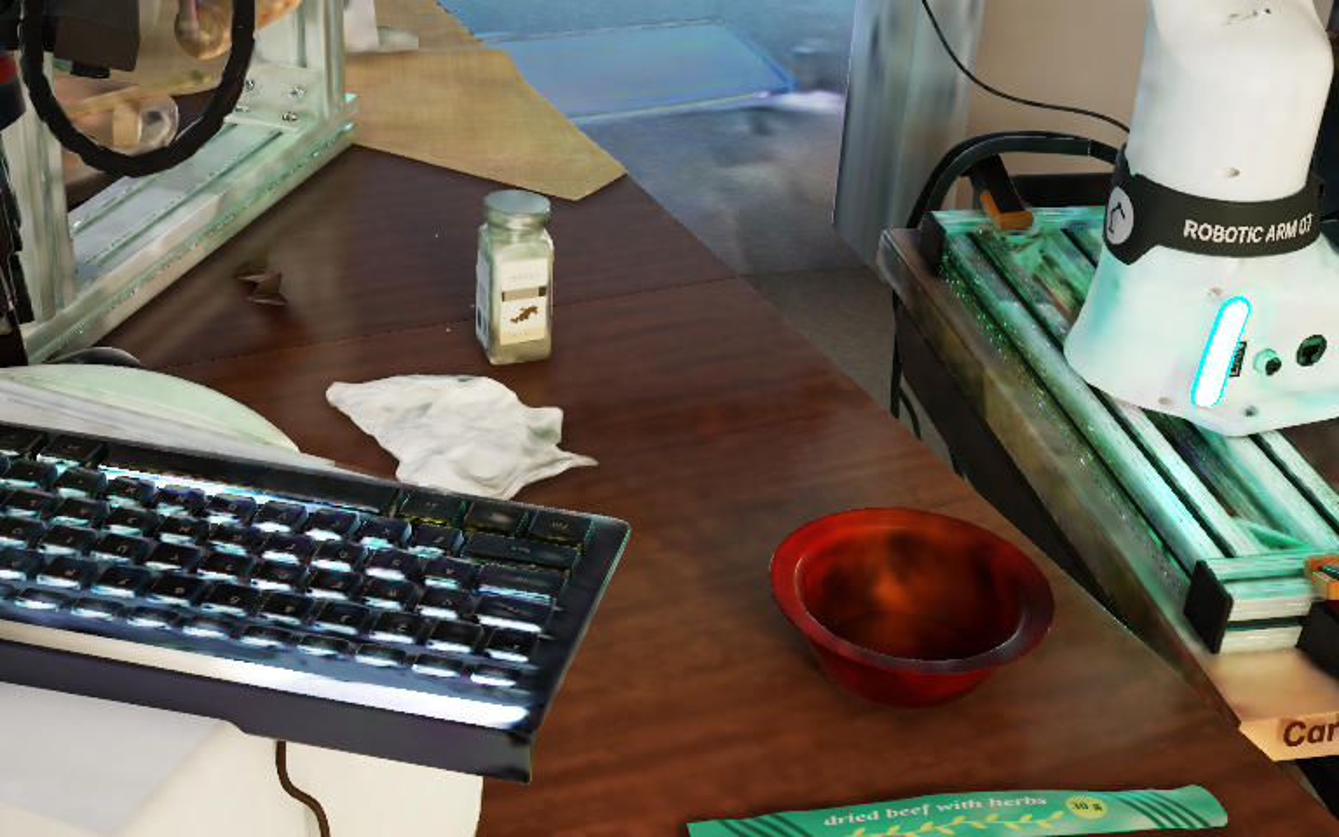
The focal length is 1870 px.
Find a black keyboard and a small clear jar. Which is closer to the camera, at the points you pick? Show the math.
Black keyboard: pixel (119, 598), depth ≈ 61.4 cm
Small clear jar: pixel (518, 288), depth ≈ 120.5 cm
Comparison: 61.4 < 120.5
Closer to the camera: black keyboard
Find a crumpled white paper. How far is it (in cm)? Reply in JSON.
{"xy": [435, 449], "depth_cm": 111.6}
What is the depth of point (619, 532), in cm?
68.2
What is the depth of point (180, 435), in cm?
74.0
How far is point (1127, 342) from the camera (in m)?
1.173
